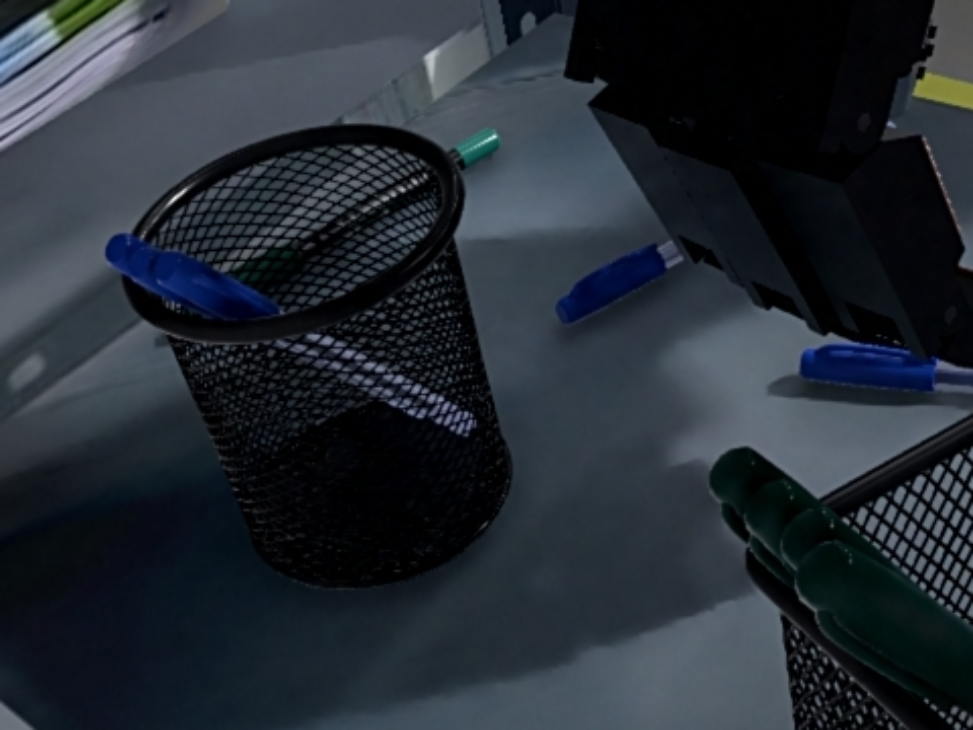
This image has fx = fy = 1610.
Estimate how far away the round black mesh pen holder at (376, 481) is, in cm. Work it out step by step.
True size ≈ 13.1 cm
Edge pixels: (247, 145), (458, 556)
Size in pixels = √((458 - 247)² + (556 - 145)²) = 462 px
Depth = focal length · true size / size in pixels = 1610 · 13.1 / 462 = 45.7 cm
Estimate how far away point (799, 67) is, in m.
0.328
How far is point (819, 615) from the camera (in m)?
0.246
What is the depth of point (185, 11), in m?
0.694
